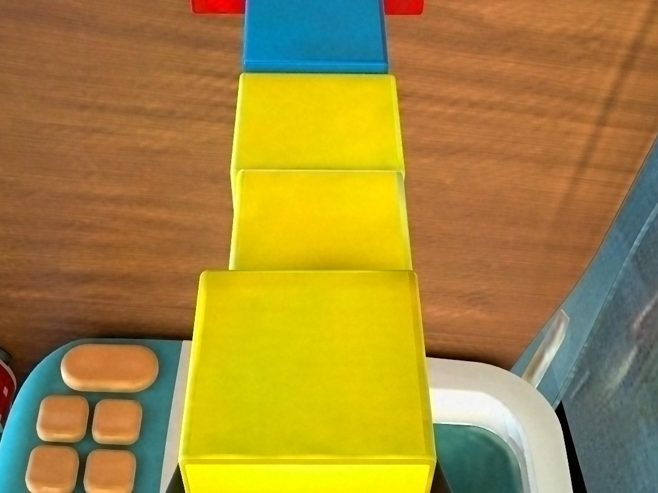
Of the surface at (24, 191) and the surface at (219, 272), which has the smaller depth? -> Of the surface at (24, 191) and the surface at (219, 272), the camera is closer to the surface at (219, 272).
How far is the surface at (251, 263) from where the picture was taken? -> The camera is separated from the surface at (251, 263) by 0.139 meters.
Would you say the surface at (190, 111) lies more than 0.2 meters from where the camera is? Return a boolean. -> true
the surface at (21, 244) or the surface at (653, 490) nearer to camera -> Out of the surface at (21, 244) and the surface at (653, 490), closest to the camera is the surface at (21, 244).
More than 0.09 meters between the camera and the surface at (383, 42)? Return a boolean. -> true
